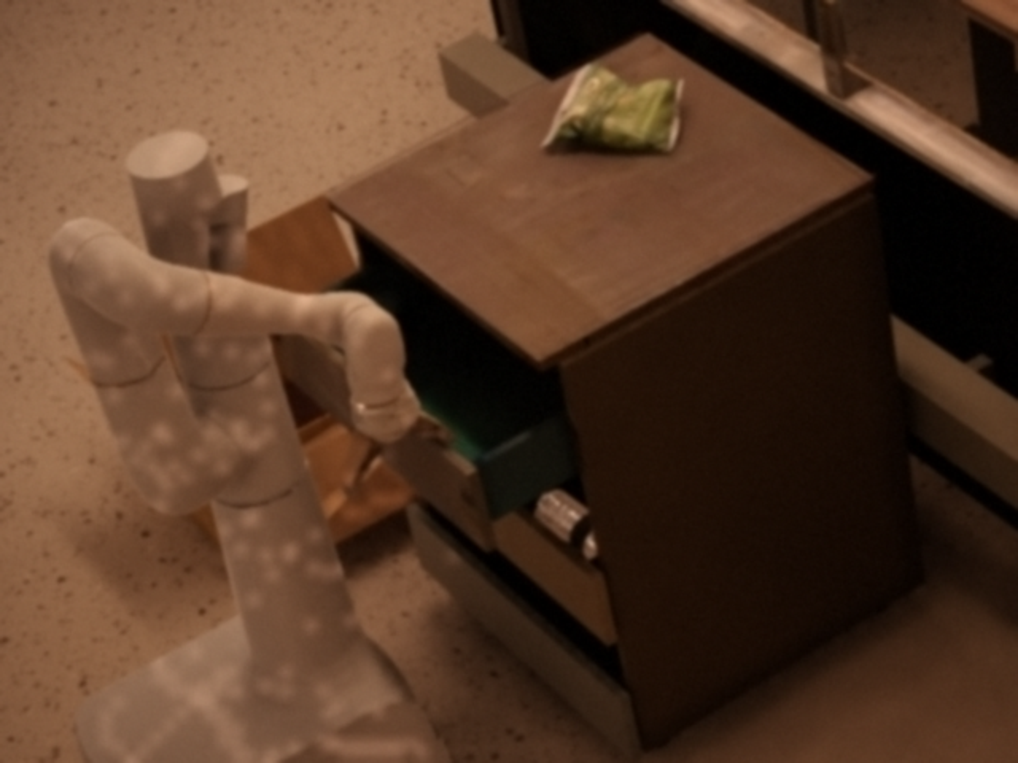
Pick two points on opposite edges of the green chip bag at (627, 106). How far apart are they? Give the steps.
Actual size ≈ 19.4 cm
Endpoints: (561, 105), (679, 108)
Apparent size = √((679 − 561)² + (108 − 105)²) = 118 px
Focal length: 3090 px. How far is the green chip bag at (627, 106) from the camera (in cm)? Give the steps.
Distance from the camera = focal length × actual size / apparent size = 3090 × 19.4 / 118 = 508.0 cm
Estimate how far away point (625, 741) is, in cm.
485.1
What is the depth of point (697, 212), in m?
4.63
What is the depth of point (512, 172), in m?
4.81
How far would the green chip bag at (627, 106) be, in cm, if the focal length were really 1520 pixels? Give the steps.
Distance from the camera = focal length × actual size / apparent size = 1520 × 19.4 / 118 = 249.9 cm
